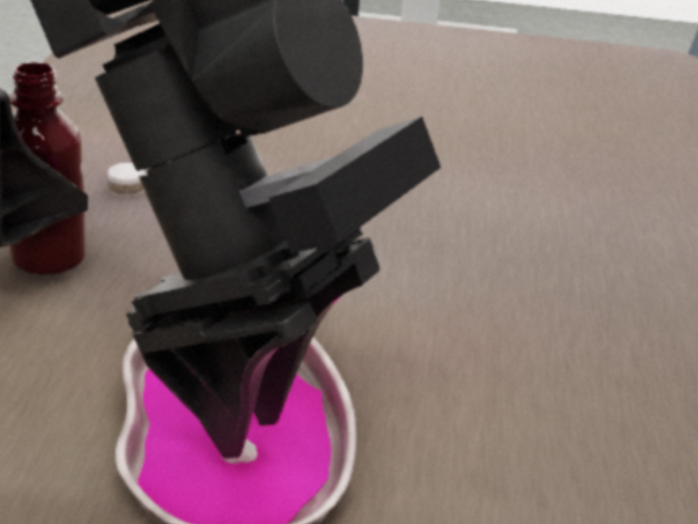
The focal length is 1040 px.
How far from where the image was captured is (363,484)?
56.0cm

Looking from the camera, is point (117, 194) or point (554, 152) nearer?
point (117, 194)

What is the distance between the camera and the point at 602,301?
29.16 inches

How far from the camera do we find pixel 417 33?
3.964 ft

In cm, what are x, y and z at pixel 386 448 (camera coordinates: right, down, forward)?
(2.1, 10.5, 58.7)

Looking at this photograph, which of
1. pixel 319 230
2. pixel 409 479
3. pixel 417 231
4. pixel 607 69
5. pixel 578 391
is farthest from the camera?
pixel 607 69

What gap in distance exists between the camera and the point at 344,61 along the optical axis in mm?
442

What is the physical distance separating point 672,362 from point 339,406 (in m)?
0.23

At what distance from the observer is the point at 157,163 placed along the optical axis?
469 millimetres

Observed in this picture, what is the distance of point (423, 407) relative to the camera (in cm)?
62.1

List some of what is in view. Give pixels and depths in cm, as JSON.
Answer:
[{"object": "kidney shaped tray", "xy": [339, 477], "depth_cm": 55.6}]

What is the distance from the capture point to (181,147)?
464 mm

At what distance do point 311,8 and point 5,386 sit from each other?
1.014 feet

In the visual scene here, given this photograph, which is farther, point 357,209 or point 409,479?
point 409,479

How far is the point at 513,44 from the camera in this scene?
3.937 feet

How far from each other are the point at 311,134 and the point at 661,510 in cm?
49.5

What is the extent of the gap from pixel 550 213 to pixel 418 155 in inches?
15.94

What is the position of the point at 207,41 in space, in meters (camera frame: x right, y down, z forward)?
(-0.059, -0.092, 0.434)
